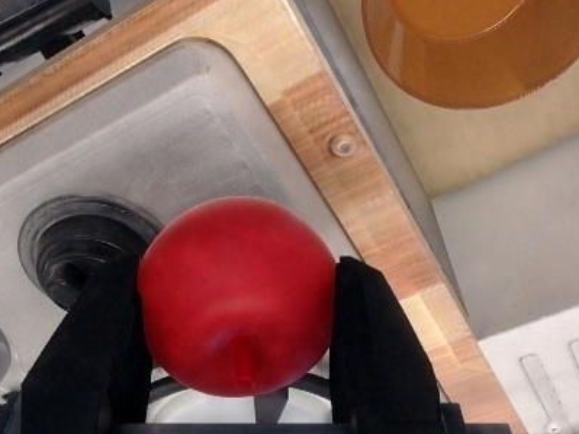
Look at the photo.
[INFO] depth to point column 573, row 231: 9.9 inches.
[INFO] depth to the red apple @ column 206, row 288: 4.7 inches.
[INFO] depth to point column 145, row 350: 5.1 inches.
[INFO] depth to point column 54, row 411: 4.0 inches.
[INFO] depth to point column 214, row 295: 4.7 inches.
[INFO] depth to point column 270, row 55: 6.6 inches.
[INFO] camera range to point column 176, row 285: 4.7 inches.
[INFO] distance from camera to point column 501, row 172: 11.7 inches.
